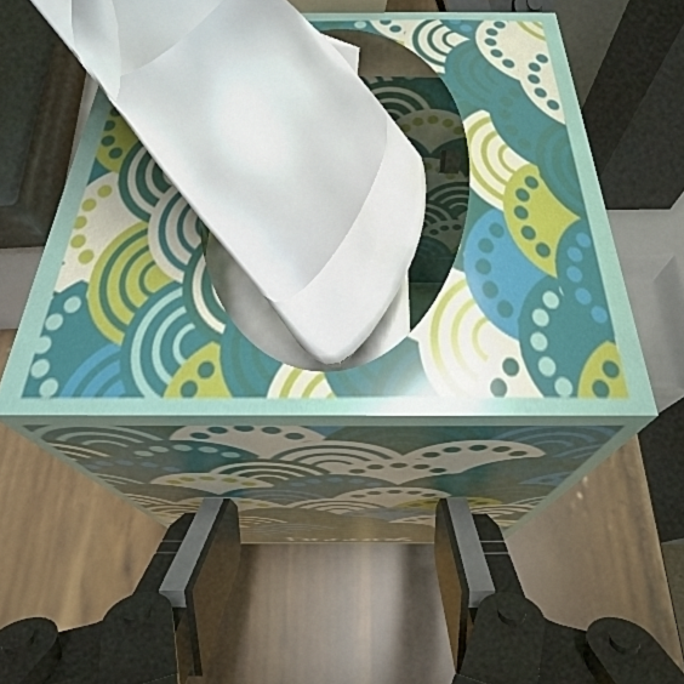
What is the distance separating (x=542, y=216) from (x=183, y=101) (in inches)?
2.71

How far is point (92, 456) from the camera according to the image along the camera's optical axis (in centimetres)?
11.7

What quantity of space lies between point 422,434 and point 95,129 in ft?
0.32

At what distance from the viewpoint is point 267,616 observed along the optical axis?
205mm

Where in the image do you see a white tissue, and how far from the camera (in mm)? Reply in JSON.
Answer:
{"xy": [149, 39], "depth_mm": 82}

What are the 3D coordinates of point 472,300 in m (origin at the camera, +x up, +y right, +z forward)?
(0.007, 0.023, 0.102)

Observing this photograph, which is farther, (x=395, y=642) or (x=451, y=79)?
(x=395, y=642)

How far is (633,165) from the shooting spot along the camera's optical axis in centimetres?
79.6

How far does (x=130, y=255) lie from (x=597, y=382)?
0.09m

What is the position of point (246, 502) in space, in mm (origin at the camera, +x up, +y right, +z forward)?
(-41, -24, 146)

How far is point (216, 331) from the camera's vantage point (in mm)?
104

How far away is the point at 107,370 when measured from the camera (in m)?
0.10

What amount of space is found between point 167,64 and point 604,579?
21.4 cm

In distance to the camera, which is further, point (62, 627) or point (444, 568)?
point (62, 627)

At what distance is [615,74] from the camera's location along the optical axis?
0.77 m

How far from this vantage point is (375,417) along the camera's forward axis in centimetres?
9.6

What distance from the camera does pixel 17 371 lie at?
102 millimetres

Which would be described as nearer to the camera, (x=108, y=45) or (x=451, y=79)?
(x=108, y=45)
